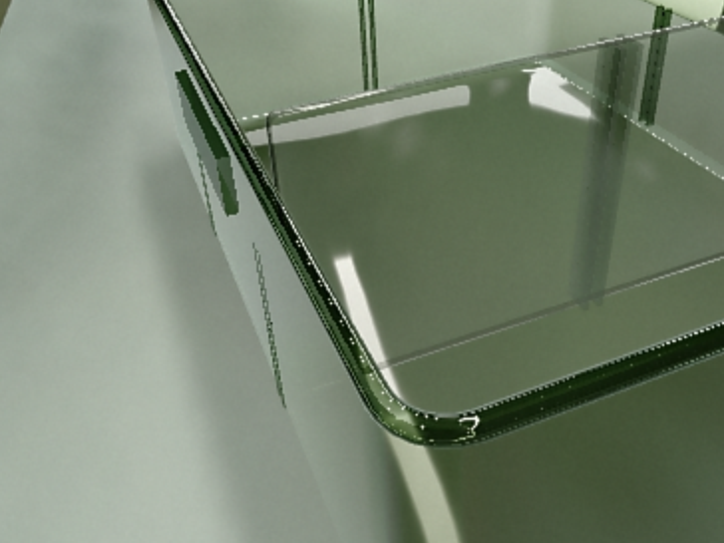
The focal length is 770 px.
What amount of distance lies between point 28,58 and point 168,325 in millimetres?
162

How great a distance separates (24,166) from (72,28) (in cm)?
10.7

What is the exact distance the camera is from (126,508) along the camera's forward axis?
0.380ft

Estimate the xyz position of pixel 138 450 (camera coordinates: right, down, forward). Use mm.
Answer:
(-35, 28, 124)

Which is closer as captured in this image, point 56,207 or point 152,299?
point 152,299

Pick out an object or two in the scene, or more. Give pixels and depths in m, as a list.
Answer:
- long clear divider [643, 189]: 0.130 m

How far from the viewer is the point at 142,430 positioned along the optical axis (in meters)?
0.127

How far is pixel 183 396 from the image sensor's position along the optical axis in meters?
0.132

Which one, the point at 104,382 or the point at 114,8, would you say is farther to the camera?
the point at 114,8

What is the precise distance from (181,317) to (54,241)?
0.143 feet

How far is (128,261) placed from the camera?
164 millimetres

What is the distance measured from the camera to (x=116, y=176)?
0.635 ft

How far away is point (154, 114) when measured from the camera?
0.725ft

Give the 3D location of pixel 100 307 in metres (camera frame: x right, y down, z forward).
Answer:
(-0.051, 0.007, 0.153)

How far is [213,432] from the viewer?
12.6cm

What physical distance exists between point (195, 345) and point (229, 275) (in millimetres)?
21

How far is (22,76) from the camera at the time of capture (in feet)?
0.818

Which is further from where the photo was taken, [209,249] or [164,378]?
[209,249]
